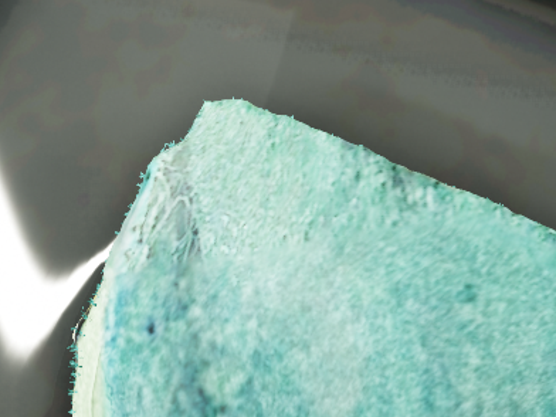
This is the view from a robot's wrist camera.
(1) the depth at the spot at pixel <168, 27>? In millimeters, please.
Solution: 129 mm
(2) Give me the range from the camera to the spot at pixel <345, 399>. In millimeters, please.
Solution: 90 mm
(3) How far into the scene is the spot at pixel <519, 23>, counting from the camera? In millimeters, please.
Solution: 125 mm
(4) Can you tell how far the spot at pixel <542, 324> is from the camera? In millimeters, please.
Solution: 92 mm
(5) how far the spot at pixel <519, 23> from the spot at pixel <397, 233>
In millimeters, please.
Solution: 50 mm
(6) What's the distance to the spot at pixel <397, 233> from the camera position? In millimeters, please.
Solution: 95 mm
